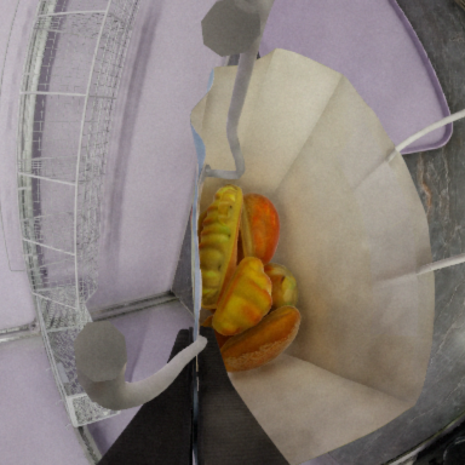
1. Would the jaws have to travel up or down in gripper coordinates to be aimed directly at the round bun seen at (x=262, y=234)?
In the tool frame, pointing straight at the round bun seen at (x=262, y=234) requires the gripper to move down.
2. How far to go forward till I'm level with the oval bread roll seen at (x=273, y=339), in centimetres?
8.6 cm.
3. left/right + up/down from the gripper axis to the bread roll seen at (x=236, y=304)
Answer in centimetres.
To center the bread roll seen at (x=236, y=304) on the tool axis, the gripper moves 3.9 cm right and 8.8 cm down.
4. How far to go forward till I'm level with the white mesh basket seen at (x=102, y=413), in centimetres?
9.3 cm.
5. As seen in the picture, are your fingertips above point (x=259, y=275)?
No.
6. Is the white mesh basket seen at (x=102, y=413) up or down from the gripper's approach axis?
To aim directly at the white mesh basket seen at (x=102, y=413), the end effector must shift, in its own frame, down.
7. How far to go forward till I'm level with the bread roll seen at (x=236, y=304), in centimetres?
10.8 cm.
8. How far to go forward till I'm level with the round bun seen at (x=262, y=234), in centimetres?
17.6 cm.
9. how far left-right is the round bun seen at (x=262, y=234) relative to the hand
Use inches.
For the round bun seen at (x=262, y=234): 2.9 in right.
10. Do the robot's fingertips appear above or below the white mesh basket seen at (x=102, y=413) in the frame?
In the frame, the robot's fingertips are above the white mesh basket seen at (x=102, y=413).
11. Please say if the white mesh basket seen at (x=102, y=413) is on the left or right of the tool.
That's left.
